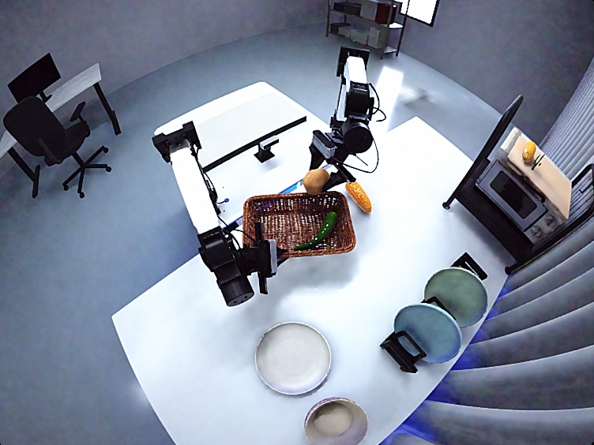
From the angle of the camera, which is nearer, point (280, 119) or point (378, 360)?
point (378, 360)

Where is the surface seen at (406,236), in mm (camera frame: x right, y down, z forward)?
(363, 46, 794)

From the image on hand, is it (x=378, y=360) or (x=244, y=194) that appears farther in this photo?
(x=244, y=194)

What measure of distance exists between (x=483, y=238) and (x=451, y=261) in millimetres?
208

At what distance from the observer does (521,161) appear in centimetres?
54.2

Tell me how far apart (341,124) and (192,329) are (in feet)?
2.84

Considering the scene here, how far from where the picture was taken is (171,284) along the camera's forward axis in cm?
69.6

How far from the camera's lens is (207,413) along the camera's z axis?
509mm

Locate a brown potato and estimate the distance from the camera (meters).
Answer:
(316, 180), 0.638 meters

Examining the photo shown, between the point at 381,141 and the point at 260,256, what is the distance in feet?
2.67

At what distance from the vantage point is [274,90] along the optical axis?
4.086 ft

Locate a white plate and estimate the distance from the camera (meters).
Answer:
(302, 368), 0.584 meters

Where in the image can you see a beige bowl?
(328, 416)

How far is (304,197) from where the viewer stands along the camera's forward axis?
2.353 feet

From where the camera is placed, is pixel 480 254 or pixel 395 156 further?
pixel 395 156

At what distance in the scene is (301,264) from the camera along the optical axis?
74.1 cm

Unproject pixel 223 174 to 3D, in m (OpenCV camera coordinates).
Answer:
(-0.278, -0.182, 0.934)

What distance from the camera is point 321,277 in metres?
0.72

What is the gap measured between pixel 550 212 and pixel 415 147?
2.141 ft

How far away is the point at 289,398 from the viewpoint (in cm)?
54.4

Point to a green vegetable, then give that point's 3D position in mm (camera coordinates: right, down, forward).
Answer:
(328,222), at (84, 1, 682)
